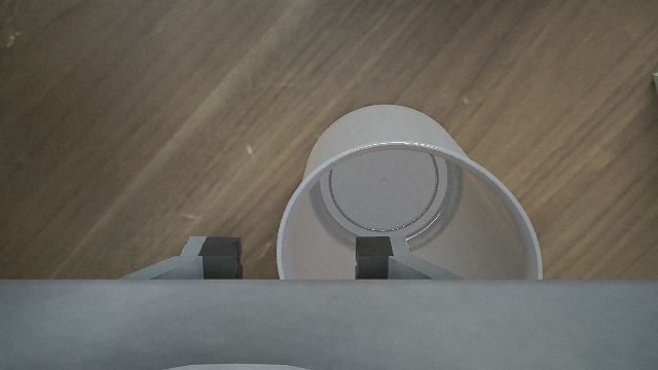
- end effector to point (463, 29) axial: 91 millimetres
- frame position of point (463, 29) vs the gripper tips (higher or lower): higher
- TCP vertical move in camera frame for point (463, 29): up
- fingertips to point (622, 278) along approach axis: 91 millimetres
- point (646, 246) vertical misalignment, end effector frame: 35 millimetres down
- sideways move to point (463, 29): 63 millimetres right
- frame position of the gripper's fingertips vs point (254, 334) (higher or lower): higher
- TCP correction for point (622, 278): 143 millimetres right / 50 millimetres down
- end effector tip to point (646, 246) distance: 180 millimetres
